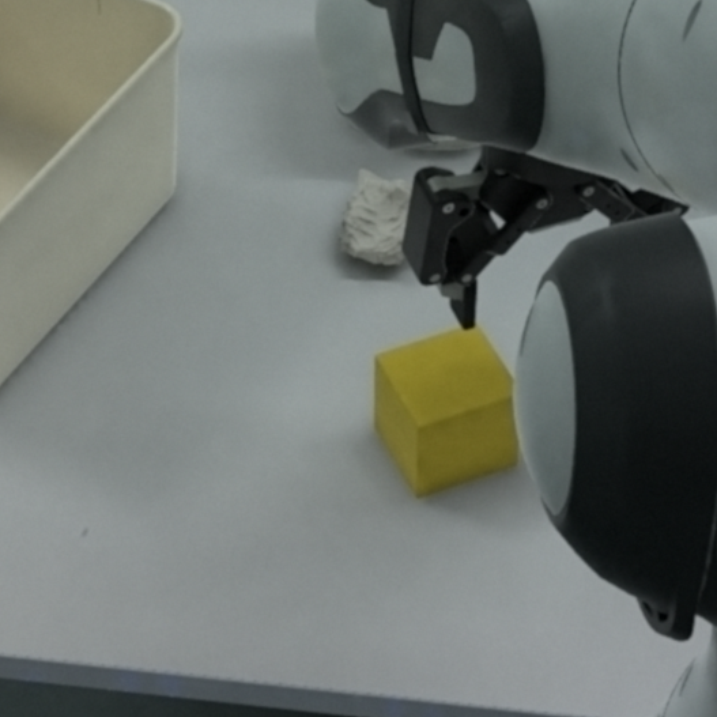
dist the yellow cube at (449, 378) to the point at (622, 261), in meters?
Answer:
0.68 metres
dist the point at (388, 417) to the point at (451, 14), in meters?
Answer:
0.50 metres
dist the point at (304, 691) to the point at (53, 671), in meters?
Answer:
0.13 metres
dist the point at (489, 415) to the point at (568, 381), in meters?
Answer:
0.68 metres
nearer the camera? the point at (622, 261) or the point at (53, 671)
Answer:
the point at (622, 261)
what depth is the point at (568, 381) at
Measure in meters.
Answer:
0.71 metres
Please tell me the depth of the yellow cube at (449, 378) as seen from the camera. Measure in meters.
Answer:
1.39 metres
